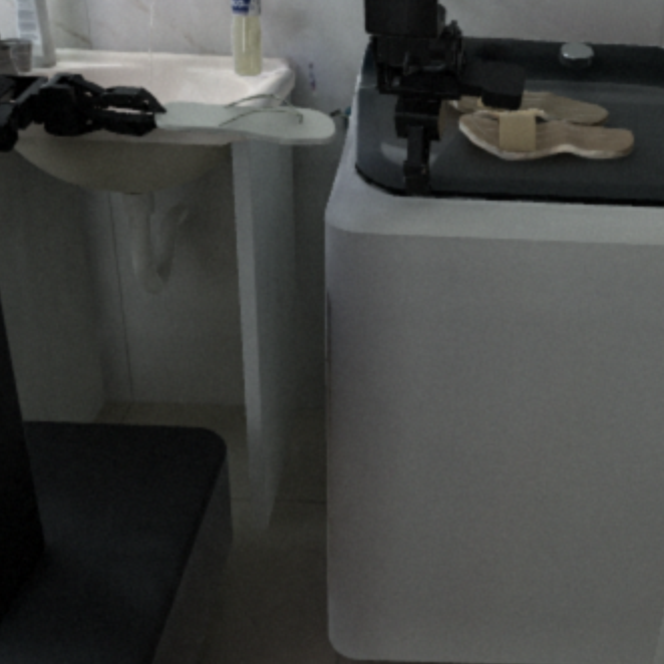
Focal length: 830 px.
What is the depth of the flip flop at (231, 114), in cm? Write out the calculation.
Real span ~ 26.1 cm
Opposite edges: (162, 106), (334, 126)
Span in pixels = sqrt((334 - 162)**2 + (126 - 106)**2) = 173 px
Depth = focal length * real span / span in pixels = 830 * 26.1 / 173 = 125.2 cm
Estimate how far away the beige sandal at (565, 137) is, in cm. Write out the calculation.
Real span ~ 24.4 cm
Opposite edges: (469, 137), (633, 137)
Span in pixels = 633 - 469 = 164 px
Depth = focal length * real span / span in pixels = 830 * 24.4 / 164 = 123.5 cm
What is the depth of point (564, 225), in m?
1.11
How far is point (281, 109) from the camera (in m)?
1.28
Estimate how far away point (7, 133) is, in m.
1.17
